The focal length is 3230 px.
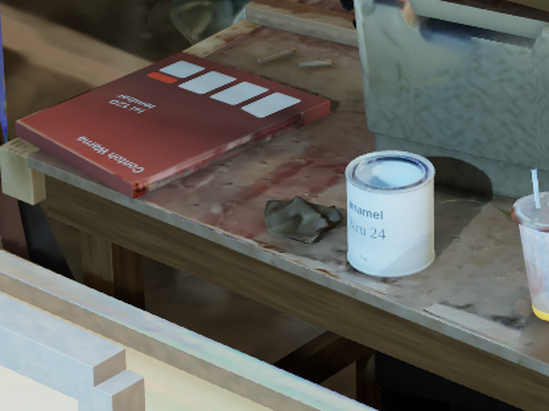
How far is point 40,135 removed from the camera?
4.32 metres

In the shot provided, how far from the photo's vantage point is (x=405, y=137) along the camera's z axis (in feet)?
13.69

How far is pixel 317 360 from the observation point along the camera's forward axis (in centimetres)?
486.9

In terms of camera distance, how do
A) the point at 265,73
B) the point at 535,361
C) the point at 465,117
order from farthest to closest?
1. the point at 265,73
2. the point at 465,117
3. the point at 535,361

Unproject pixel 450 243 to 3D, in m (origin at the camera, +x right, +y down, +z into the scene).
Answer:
(0.222, 0.047, 4.071)

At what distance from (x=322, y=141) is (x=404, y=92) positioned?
0.24 meters

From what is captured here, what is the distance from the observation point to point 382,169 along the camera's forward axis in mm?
4045

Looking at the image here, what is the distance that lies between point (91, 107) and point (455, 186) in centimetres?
53.0

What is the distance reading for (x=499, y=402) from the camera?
4.70 metres

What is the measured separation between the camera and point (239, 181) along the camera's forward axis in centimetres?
423.6

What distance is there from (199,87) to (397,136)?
373 millimetres

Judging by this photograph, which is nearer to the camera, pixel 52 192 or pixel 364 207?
pixel 364 207

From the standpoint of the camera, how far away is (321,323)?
4086 millimetres

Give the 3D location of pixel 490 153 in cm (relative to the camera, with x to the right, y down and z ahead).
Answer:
(27.5, -6.6, 411.5)

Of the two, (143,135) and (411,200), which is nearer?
(411,200)

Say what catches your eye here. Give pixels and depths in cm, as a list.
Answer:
- long brown wooden plank (337, 27): 459.1 cm
- white paint can (408, 178): 404.5 cm
- red catalog book (112, 119): 435.5 cm

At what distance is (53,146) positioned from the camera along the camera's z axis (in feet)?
14.12

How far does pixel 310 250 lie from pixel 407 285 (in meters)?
0.15
